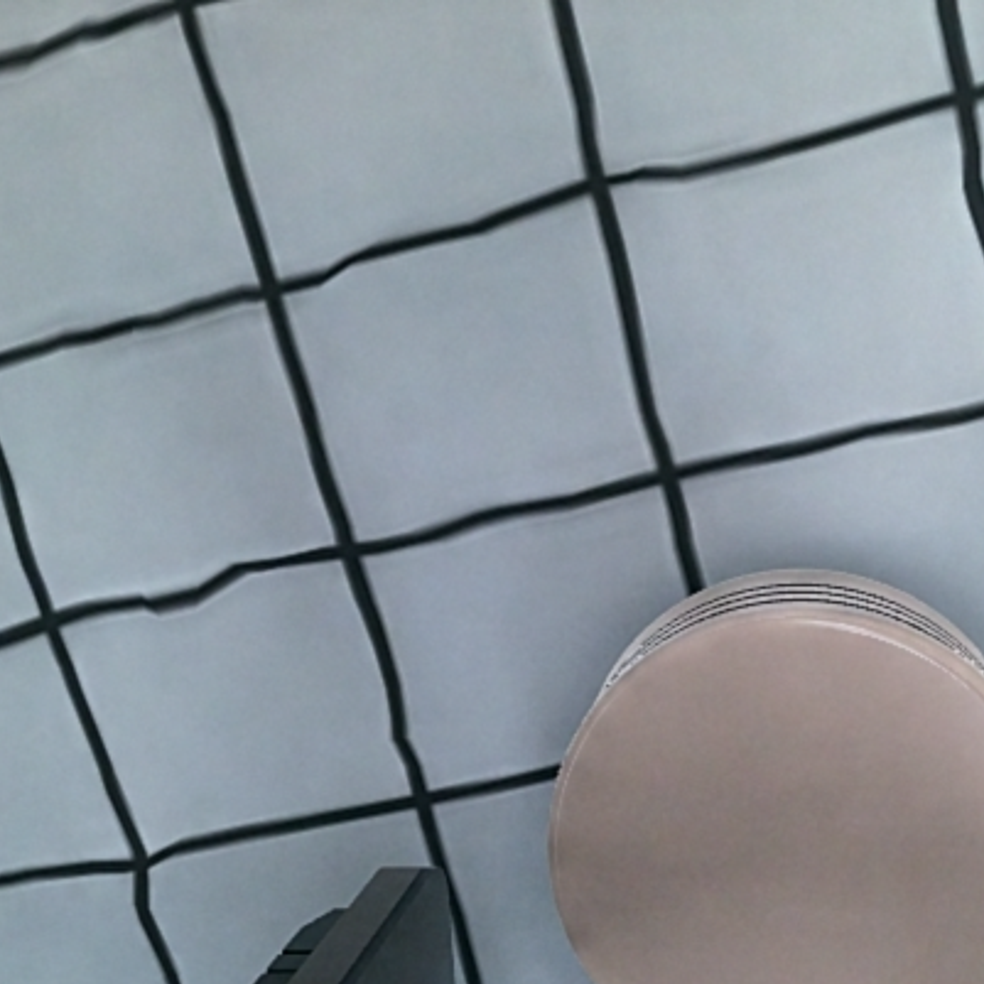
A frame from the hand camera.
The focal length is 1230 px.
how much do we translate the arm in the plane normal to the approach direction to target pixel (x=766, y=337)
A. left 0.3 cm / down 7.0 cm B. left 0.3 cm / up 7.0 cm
B. left 0.3 cm / up 7.0 cm
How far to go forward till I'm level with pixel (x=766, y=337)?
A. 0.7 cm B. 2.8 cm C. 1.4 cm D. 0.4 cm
B. 2.8 cm
